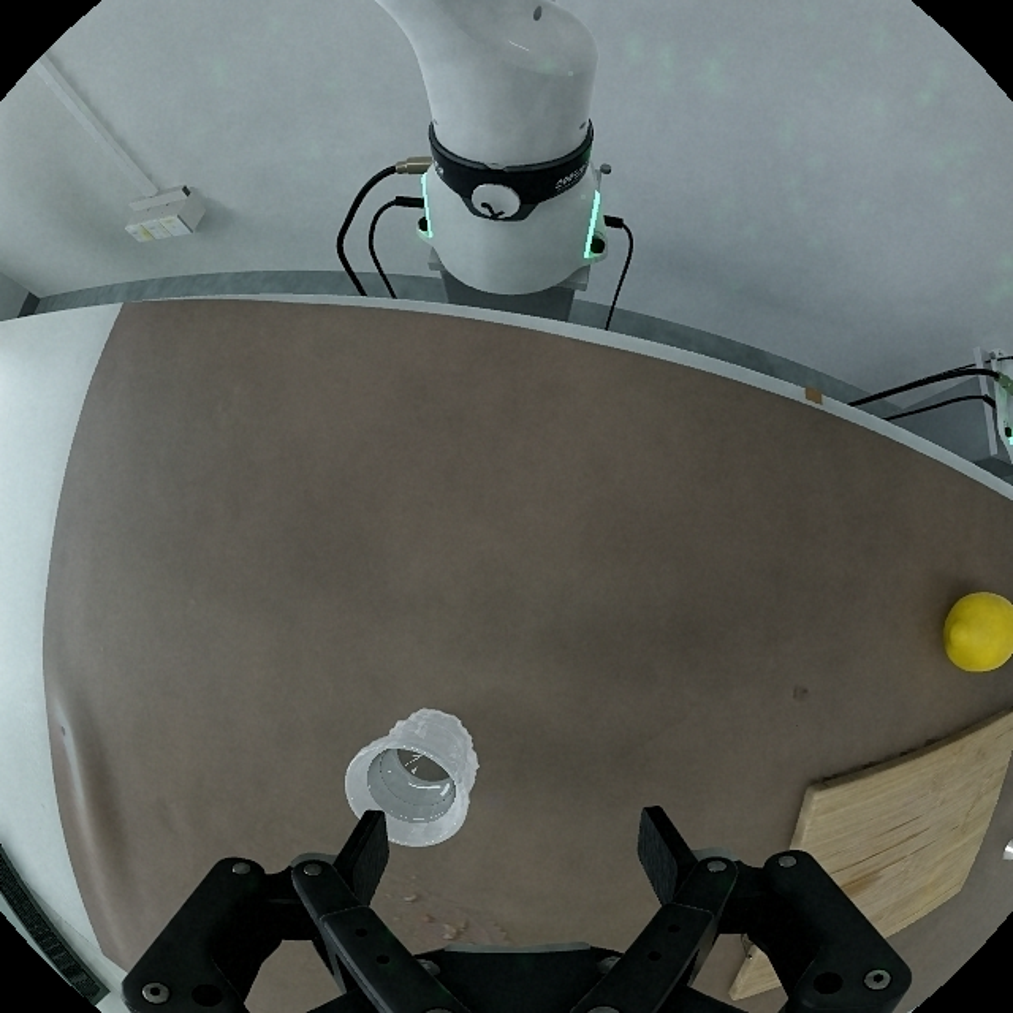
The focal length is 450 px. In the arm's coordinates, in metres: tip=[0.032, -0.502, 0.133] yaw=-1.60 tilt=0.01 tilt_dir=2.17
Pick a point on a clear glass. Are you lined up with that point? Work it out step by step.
Clear glass: at (423, 804)
Going straight down, the gripper lands at: (512, 727)
Gap right in the picture ≈ -0.043 m
Gap up in the picture ≈ -0.028 m
Picture right, in the arm's axes = (cos(yaw), sin(yaw)) = (cos(-1.60), sin(-1.60)) = (-0.029, -1.000)
Picture up, in the arm's axes = (-sin(yaw), cos(yaw)) = (1.000, -0.029)
Move = gap right × picture right + gap up × picture up = -0.043 × (-0.029, -1.000) + (-0.028) × (1.000, -0.029) = (-0.027, 0.044) m
New position = tip + move = (0.032, -0.502) + (-0.027, 0.044) = (0.005, -0.458) m
Length of the move = √((-0.027)² + 0.044²) = 0.052 m
Lined up (within 0.02 m)? 0.052 ≥ 0.02, so no
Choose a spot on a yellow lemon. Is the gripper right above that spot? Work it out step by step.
Yellow lemon: at (983, 629)
Going straight down, the gripper lands at: (512, 727)
Gap right in the picture ≈ 0.339 m
Gap up in the picture ≈ 0.029 m
Picture right, in the arm's axes = (cos(yaw), sin(yaw)) = (cos(-1.60), sin(-1.60)) = (-0.029, -1.000)
Picture up, in the arm's axes = (-sin(yaw), cos(yaw)) = (1.000, -0.029)
Move = gap right × picture right + gap up × picture up = 0.339 × (-0.029, -1.000) + 0.029 × (1.000, -0.029) = (0.019, -0.340) m
New position = tip + move = (0.032, -0.502) + (0.019, -0.340) = (0.051, -0.842) m
Length of the move = √(0.019² + (-0.340)²) = 0.341 m
Lined up (within 0.02 m)? 0.341 ≥ 0.02, so no
